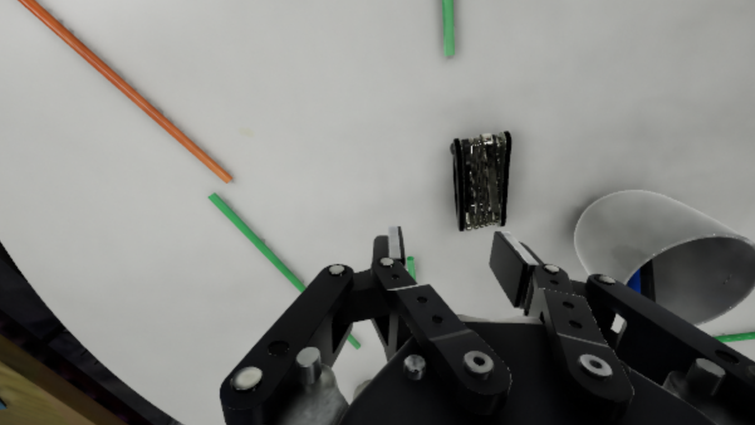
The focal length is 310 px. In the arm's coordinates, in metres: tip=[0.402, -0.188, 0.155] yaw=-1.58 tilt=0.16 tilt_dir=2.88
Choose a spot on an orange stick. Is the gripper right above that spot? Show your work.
Orange stick: at (152, 111)
Going straight down, the gripper lands at: (427, 165)
Gap right in the picture ~ -0.227 m
Gap up in the picture ~ 0.033 m
Picture right, in the arm's axes = (cos(yaw), sin(yaw)) = (cos(-1.58), sin(-1.58)) = (-0.009, -1.000)
Picture up, in the arm's axes = (-sin(yaw), cos(yaw)) = (1.000, -0.009)
Move = gap right * picture right + gap up * picture up = -0.227 * (-0.009, -1.000) + 0.033 * (1.000, -0.009) = (0.035, 0.227) m
New position = tip + move = (0.402, -0.188) + (0.035, 0.227) = (0.437, 0.039) m
Distance to move = sqrt(0.035**2 + 0.227**2) = 0.230 m
Lined up (within 0.02 m)? 0.230 >= 0.02, so no
